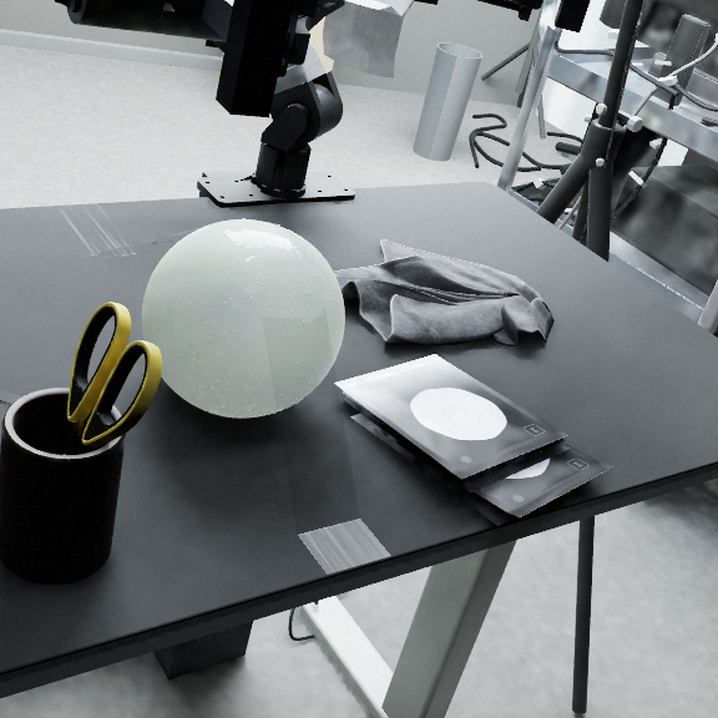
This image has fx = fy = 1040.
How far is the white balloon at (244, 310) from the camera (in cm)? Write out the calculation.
True span: about 16.1 cm
Edges: (165, 381), (316, 248)
Span in the image = sqrt((316 - 165)^2 + (381 - 248)^2) = 201 px
Distance = focal length * true span / span in the image = 1040 * 16.1 / 201 = 83.3 cm
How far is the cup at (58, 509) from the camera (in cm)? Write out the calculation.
True span: about 13.0 cm
Edges: (55, 584), (65, 387)
Span in the image = sqrt((65 - 55)^2 + (584 - 387)^2) = 197 px
Distance = focal length * true span / span in the image = 1040 * 13.0 / 197 = 68.6 cm
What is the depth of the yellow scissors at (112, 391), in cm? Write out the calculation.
True span: about 8.6 cm
Edges: (101, 446), (128, 312)
Span in the image = sqrt((128 - 101)^2 + (446 - 312)^2) = 137 px
Distance = focal length * true span / span in the image = 1040 * 8.6 / 137 = 65.3 cm
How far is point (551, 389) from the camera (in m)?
1.033
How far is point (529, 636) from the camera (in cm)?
190.1
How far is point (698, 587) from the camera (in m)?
2.114
